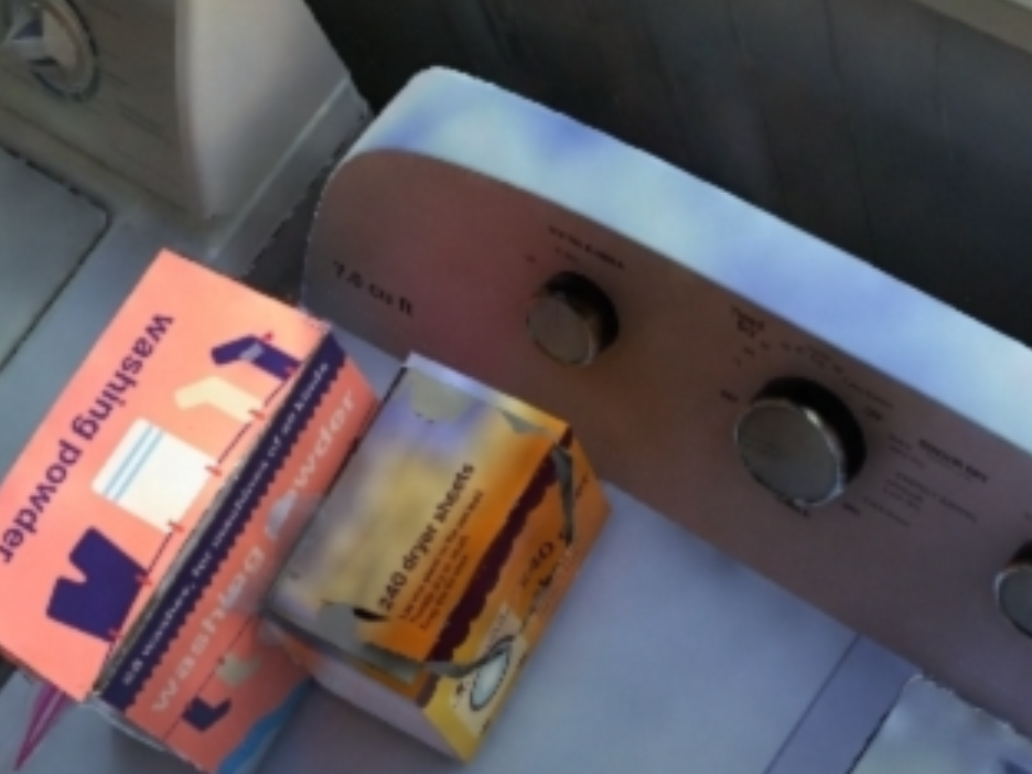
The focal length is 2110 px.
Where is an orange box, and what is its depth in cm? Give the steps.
Pixel: (51, 593)
Endpoints: (82, 700), (316, 317)
Apparent size = √((316 − 82)² + (700 − 317)²) = 449 px
Physical size ≈ 23.0 cm
Distance from the camera = focal length × physical size / apparent size = 2110 × 23.0 / 449 = 108.1 cm
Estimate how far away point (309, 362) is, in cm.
110.1
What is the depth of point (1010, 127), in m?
1.308
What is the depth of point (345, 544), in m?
1.152
